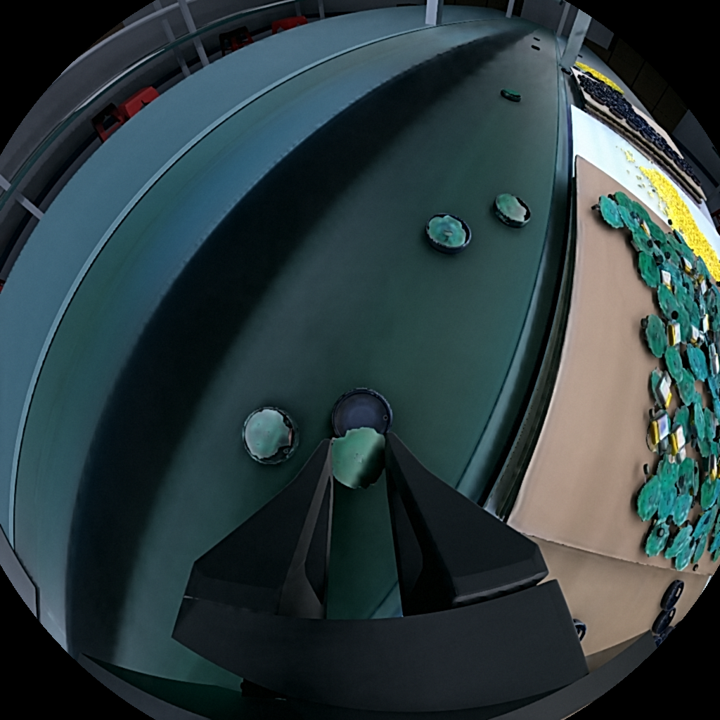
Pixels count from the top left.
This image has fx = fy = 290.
### the spot at pixel 402,179 vs the spot at pixel 597,332, which is further away
(A) the spot at pixel 402,179
(B) the spot at pixel 597,332
A

### What's the depth to the spot at pixel 160,330?
(A) 33.8 cm
(B) 16.5 cm
B

### Which is further into the scene, the spot at pixel 271,269 or the spot at pixel 337,607?
(A) the spot at pixel 271,269
(B) the spot at pixel 337,607
A

### Less than 6.7 cm between the lens and the spot at pixel 544,394?
(A) No
(B) Yes
A

### Please tell me the depth of the green circuit board located at 652,333 as seen from the camera.
(A) 16.9 cm
(B) 10.5 cm
B

